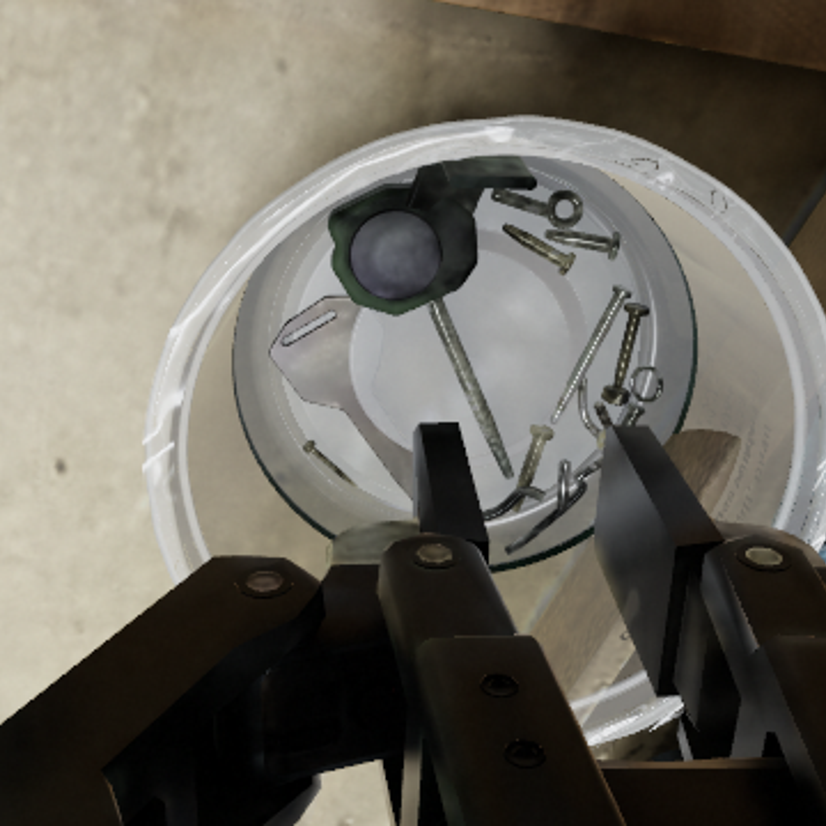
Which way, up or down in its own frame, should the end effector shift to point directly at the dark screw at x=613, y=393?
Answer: down
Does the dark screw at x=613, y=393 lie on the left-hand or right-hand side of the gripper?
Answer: right
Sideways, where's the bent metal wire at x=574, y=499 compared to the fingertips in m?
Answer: right: 0.025
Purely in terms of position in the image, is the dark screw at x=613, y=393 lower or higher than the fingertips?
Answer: higher
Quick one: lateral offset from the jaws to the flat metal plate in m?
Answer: left: 0.033
